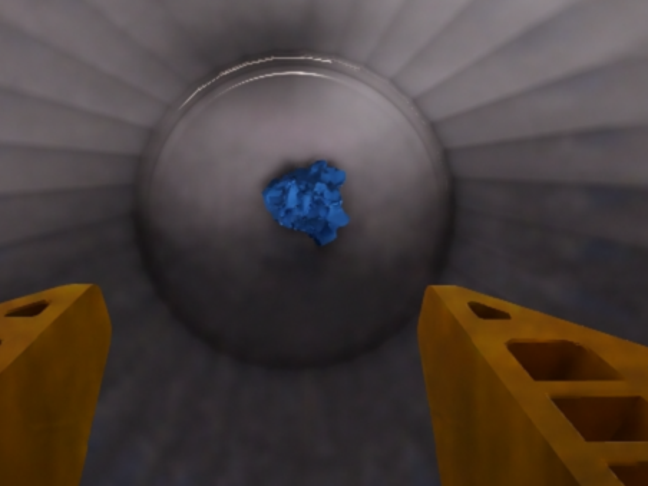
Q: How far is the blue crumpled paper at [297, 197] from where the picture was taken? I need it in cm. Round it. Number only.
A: 28
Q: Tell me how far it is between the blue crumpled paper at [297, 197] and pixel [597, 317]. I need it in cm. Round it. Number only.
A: 16
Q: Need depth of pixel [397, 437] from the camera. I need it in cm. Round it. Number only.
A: 24
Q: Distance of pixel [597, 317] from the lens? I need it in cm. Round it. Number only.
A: 18
